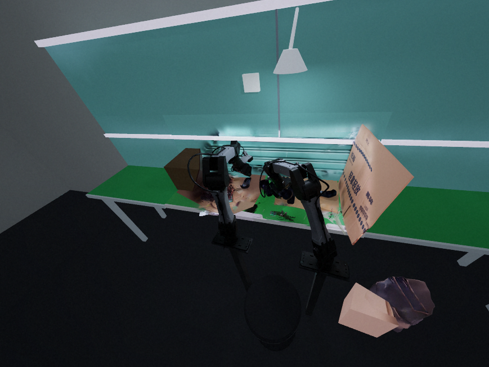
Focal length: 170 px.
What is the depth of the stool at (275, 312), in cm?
90.3
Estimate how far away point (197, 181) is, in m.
1.174
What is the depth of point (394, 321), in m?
0.901
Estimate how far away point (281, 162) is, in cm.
77.2
